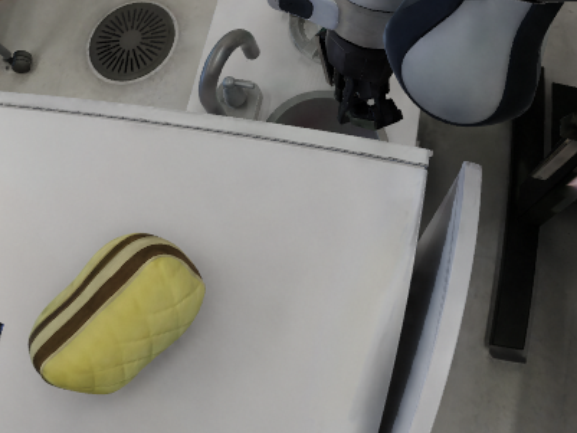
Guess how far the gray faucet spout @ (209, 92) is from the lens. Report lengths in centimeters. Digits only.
57.7
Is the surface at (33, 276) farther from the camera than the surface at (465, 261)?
Yes
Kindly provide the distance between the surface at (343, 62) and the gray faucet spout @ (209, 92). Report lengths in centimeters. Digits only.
15.8
